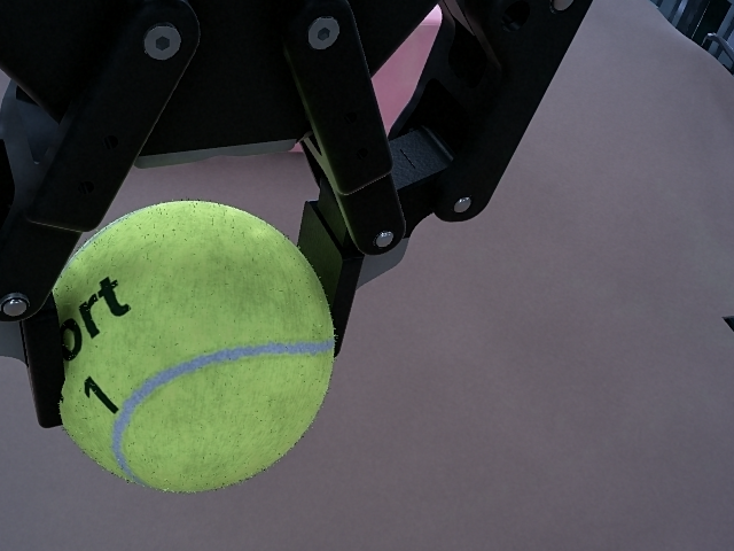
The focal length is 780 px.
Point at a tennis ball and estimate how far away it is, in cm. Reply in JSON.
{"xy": [241, 346], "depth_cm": 15.7}
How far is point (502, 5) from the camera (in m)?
0.137
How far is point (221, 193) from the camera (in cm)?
56.3
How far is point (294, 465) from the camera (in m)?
0.404
